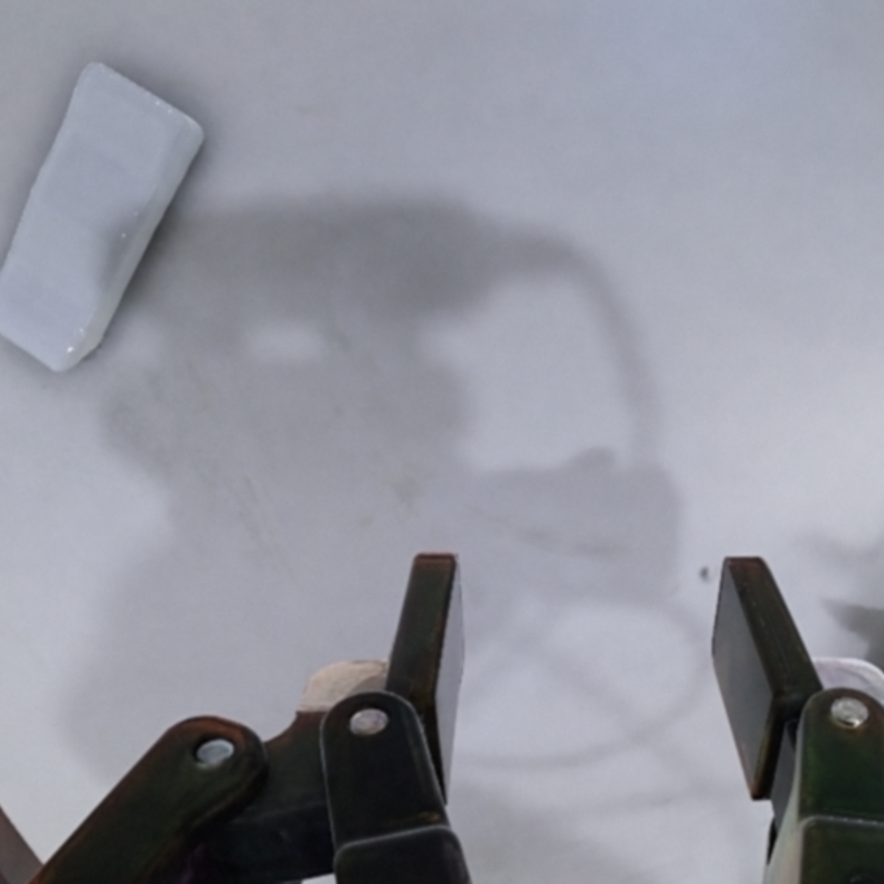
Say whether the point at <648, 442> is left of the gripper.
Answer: No.
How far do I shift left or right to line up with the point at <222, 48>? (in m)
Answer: 0.083 m to the left.
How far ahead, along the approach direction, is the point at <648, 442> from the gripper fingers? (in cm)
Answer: About 7.6 cm.
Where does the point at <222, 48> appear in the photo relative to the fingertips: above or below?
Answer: Above.
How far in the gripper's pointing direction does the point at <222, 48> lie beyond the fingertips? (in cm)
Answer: About 7.3 cm.
